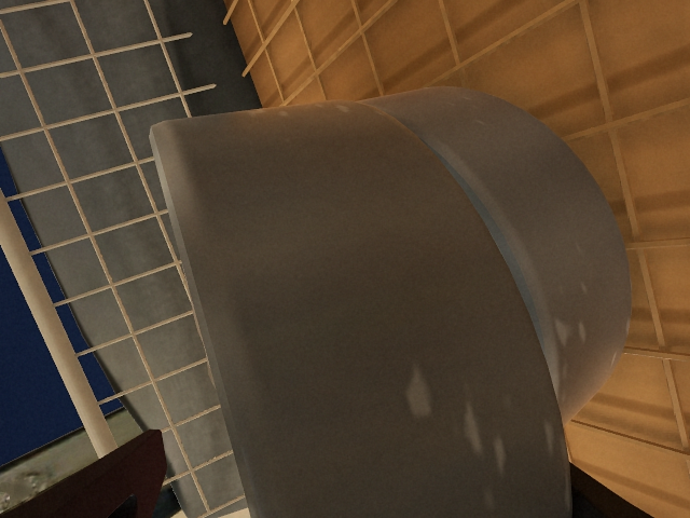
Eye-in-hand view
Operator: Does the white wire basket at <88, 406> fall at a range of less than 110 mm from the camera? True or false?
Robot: false
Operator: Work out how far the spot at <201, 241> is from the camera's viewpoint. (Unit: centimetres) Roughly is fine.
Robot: Approximately 6 cm.
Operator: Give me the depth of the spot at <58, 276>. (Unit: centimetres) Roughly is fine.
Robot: About 36 cm.
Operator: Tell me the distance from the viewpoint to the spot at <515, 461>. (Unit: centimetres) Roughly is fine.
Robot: Somewhere near 6 cm.
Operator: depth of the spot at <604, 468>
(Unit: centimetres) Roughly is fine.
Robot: About 17 cm.
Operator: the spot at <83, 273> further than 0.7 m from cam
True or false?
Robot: false
